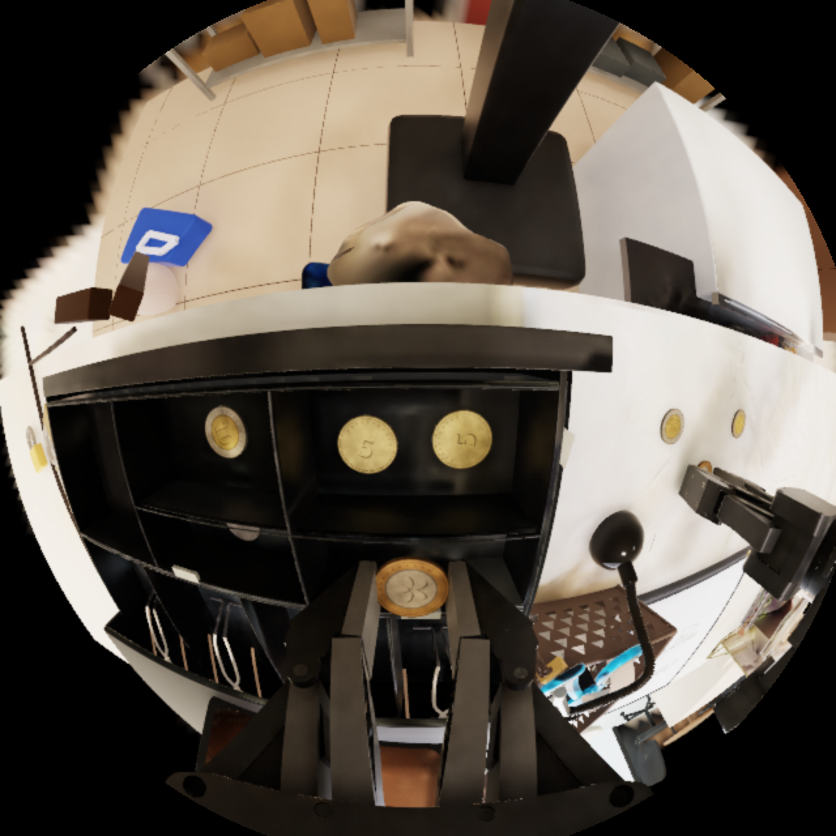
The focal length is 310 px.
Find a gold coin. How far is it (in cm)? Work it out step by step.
Pixel: (365, 455)
Edge pixels: (337, 444), (396, 444)
Apparent span = 396 - 337 = 59 px
Real span ≈ 2.7 cm
Depth = focal length × real span / apparent span = 310 × 2.7 / 59 = 14.2 cm
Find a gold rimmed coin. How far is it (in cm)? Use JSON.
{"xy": [416, 592], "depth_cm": 10.3}
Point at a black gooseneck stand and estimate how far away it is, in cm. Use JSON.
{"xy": [615, 536], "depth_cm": 16.5}
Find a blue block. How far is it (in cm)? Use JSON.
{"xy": [176, 246], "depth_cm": 74.8}
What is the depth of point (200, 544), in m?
0.142
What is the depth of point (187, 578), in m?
0.111
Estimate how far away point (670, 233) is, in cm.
42.7
